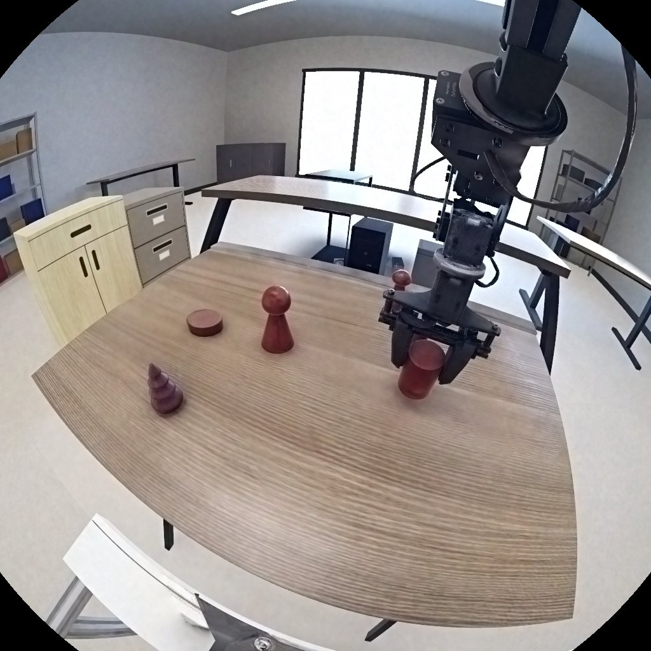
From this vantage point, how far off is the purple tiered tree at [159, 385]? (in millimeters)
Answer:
209
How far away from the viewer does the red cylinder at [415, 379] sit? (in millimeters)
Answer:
233
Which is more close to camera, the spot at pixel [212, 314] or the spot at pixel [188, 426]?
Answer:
spot at pixel [188, 426]
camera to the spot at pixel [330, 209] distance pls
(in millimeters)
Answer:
391
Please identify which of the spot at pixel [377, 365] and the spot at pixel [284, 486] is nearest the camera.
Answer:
spot at pixel [284, 486]
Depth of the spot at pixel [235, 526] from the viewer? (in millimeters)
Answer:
157
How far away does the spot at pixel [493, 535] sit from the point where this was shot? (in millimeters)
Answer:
150
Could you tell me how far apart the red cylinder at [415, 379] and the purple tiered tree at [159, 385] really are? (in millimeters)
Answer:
222
